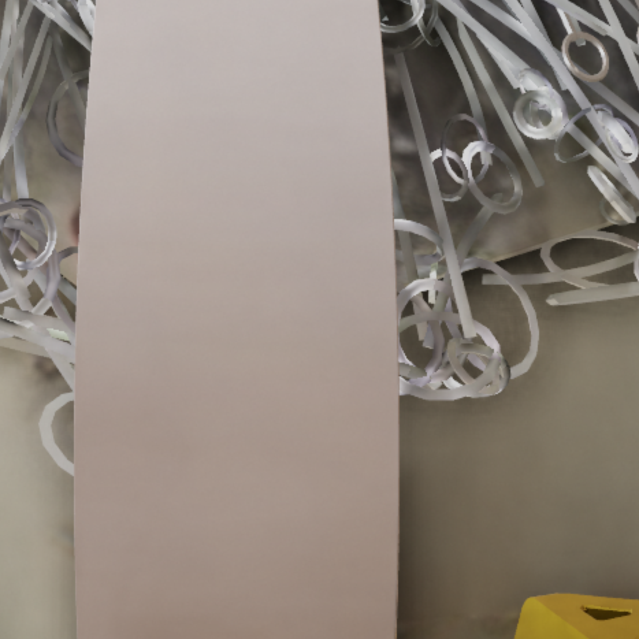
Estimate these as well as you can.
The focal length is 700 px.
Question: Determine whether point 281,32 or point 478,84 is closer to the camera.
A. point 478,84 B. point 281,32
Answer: B. point 281,32

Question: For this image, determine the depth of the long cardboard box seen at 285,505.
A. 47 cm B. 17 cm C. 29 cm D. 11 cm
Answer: D. 11 cm

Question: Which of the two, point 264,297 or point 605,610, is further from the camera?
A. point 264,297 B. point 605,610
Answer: A. point 264,297

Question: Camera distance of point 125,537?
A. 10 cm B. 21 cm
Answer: A. 10 cm

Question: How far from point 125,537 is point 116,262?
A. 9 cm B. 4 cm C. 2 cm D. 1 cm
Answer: B. 4 cm

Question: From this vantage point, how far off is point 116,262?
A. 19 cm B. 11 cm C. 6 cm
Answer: B. 11 cm

